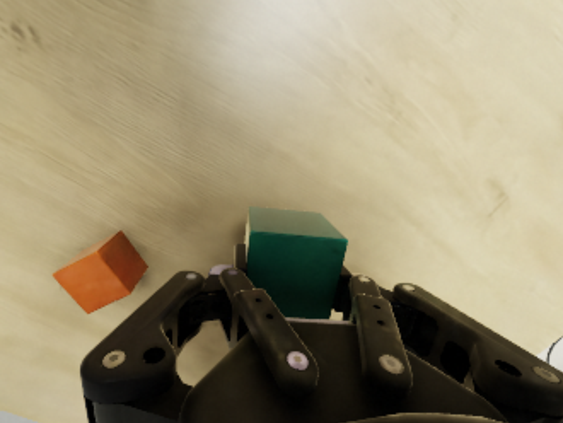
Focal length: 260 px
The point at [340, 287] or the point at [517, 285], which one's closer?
the point at [340, 287]

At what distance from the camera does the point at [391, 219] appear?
22.8 centimeters

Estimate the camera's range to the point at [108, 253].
16.2 centimeters

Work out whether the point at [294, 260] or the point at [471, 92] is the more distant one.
the point at [471, 92]

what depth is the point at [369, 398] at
6.7 centimeters

